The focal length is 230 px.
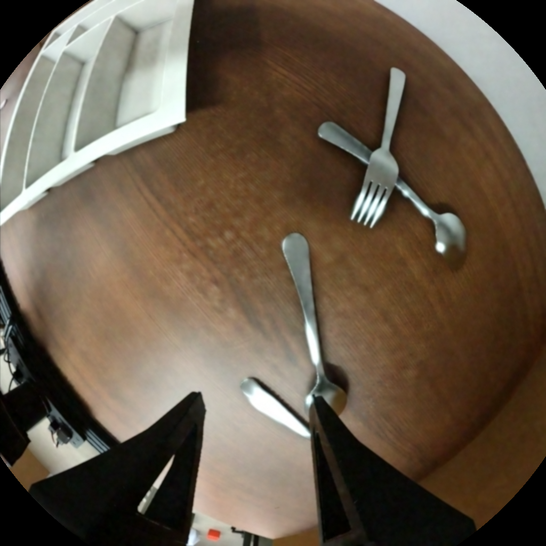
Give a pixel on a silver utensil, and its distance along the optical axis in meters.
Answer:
(259, 395), 0.189 meters

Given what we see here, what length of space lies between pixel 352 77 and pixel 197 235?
21.4 cm

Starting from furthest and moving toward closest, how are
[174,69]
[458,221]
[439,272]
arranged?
1. [439,272]
2. [458,221]
3. [174,69]

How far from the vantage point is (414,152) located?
160mm

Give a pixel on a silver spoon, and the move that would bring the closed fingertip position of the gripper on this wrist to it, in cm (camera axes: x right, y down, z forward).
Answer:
(297, 253), offset (2.6, -7.3, 8.6)

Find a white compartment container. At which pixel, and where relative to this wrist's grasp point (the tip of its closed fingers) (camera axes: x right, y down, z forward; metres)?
[107, 80], offset (-0.174, -0.270, 0.047)

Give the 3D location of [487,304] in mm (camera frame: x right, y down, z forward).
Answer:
(245, 36, 175)

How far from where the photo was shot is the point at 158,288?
18.6cm

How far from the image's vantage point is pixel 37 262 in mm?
191

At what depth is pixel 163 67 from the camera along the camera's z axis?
0.154m

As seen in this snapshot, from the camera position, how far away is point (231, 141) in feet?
0.548

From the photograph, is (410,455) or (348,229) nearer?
(348,229)

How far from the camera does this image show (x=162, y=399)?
0.203m

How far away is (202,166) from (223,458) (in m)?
0.326

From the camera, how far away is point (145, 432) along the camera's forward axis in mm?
50

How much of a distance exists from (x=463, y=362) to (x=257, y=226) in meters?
0.276

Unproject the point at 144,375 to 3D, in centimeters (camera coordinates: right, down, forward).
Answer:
(-13.8, 11.1, 20.0)

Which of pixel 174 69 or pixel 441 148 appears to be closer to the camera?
pixel 174 69

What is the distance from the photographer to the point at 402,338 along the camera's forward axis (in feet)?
0.600

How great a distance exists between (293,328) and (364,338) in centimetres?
6.5
